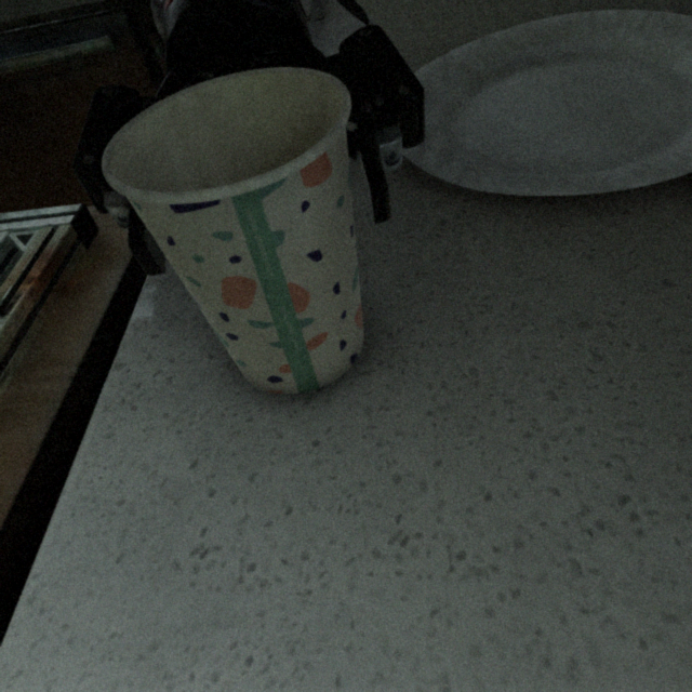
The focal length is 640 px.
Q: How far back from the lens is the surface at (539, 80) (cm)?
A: Approx. 43.1 cm.
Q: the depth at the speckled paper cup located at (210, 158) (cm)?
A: Approx. 26.7 cm.
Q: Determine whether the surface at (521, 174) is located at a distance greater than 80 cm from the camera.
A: No.
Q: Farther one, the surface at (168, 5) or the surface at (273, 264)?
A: The surface at (168, 5).
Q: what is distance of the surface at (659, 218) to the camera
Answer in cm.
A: Approx. 31.3 cm.
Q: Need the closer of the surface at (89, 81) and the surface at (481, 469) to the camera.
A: The surface at (481, 469).
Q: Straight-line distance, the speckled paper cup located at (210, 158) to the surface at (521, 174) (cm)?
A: Approx. 17.5 cm.
